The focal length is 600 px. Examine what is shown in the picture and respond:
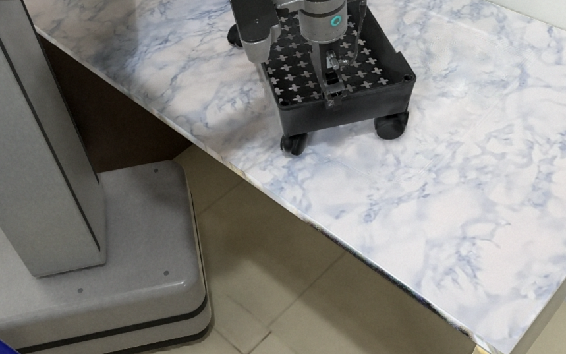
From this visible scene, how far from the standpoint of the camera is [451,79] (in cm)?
101.6

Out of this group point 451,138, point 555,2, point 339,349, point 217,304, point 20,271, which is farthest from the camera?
point 217,304

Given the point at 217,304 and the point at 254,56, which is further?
the point at 217,304

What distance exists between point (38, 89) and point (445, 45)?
2.360 feet

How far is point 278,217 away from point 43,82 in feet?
2.781

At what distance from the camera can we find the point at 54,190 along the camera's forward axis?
108.7 cm

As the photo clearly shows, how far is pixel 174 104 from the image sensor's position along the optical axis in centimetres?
101.2

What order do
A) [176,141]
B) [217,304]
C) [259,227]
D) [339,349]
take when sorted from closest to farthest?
[339,349] → [217,304] → [259,227] → [176,141]

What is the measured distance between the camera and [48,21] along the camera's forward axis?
3.953 ft

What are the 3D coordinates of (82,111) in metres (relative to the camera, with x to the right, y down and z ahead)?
(-0.523, -0.170, 1.547)

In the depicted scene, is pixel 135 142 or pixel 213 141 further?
pixel 135 142

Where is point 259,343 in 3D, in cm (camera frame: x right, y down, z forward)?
(-5.7, 41.2, 148.3)

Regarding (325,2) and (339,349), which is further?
(339,349)

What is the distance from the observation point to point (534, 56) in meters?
1.044

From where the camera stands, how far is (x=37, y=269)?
48.95 inches

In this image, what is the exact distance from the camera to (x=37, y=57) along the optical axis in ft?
3.472

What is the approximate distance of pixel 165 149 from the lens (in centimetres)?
186.5

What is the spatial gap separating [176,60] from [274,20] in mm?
490

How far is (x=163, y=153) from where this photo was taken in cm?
186.7

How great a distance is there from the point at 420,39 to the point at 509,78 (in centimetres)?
17.5

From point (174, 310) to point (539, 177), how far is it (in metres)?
0.804

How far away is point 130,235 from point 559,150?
898 mm

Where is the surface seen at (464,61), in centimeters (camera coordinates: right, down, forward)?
(31.3, -19.9, 104.5)
